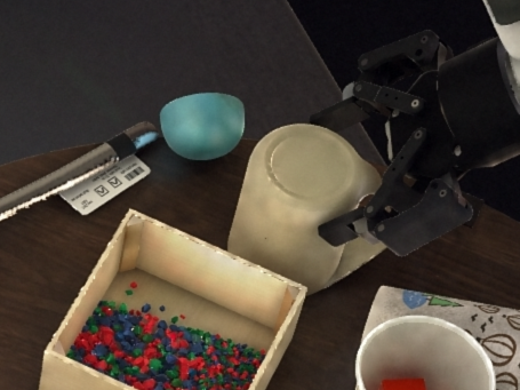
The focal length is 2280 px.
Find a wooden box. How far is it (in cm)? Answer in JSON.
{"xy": [224, 299], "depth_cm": 156.3}
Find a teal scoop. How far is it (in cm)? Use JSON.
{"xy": [194, 127], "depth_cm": 159.9}
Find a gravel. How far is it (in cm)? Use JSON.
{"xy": [196, 343], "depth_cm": 154.6}
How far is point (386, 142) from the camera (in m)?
2.98
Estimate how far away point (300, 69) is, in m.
2.54
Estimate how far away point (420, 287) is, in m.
1.60
